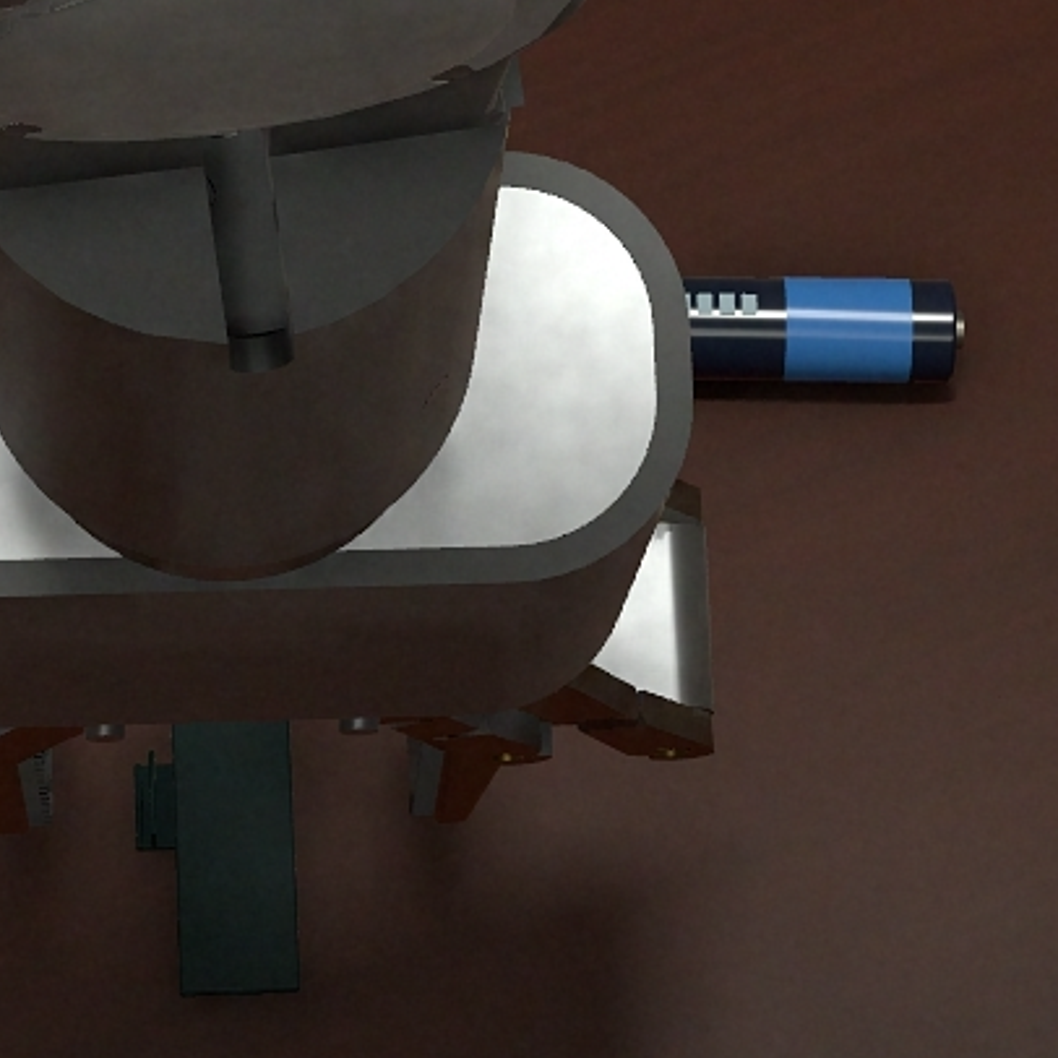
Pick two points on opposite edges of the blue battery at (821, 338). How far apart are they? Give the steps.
Actual size: about 1.4 cm
Edge pixels: (821, 380), (822, 279)
Size in the image = sqrt((822 - 821)^2 + (380 - 279)^2) = 101 px
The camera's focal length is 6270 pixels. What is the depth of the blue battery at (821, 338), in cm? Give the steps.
Distance from the camera = focal length * actual size / size in the image = 6270 * 1.4 / 101 = 86.9 cm
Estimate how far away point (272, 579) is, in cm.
61.1
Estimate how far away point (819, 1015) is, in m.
0.812
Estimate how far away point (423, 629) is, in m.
0.635
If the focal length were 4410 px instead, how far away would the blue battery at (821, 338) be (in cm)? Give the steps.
Distance from the camera = focal length * actual size / size in the image = 4410 * 1.4 / 101 = 61.1 cm
